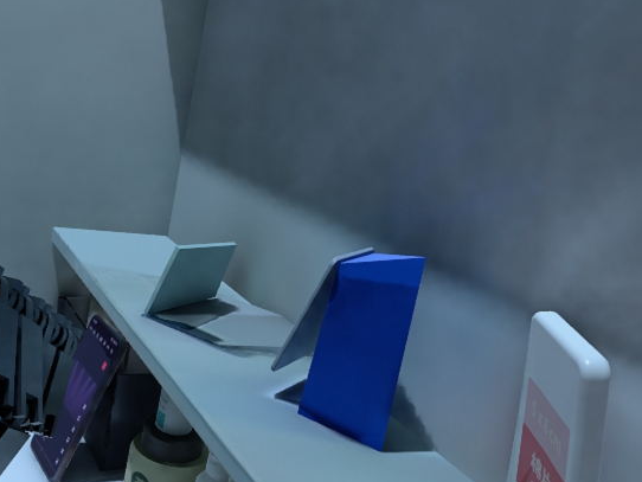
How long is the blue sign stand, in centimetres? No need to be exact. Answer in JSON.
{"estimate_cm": 12}
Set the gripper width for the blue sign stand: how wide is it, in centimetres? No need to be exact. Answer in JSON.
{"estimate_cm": 8}
